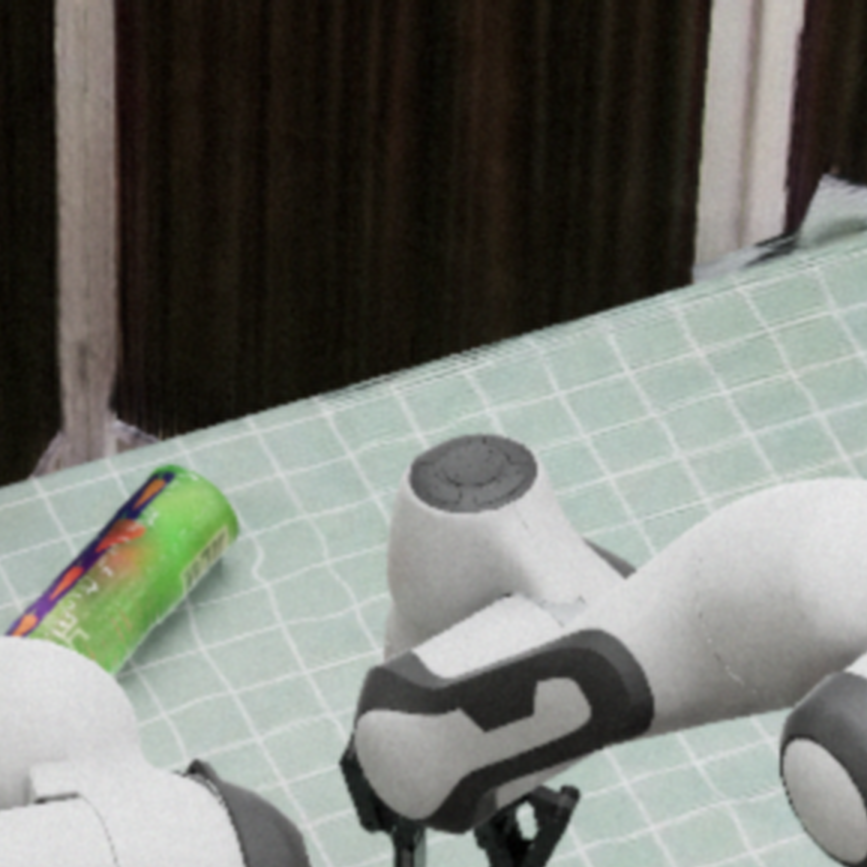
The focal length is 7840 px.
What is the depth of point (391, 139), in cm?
520.8
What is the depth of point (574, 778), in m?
4.690
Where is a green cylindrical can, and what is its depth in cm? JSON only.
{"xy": [160, 517], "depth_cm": 472.4}
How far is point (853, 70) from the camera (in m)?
5.004
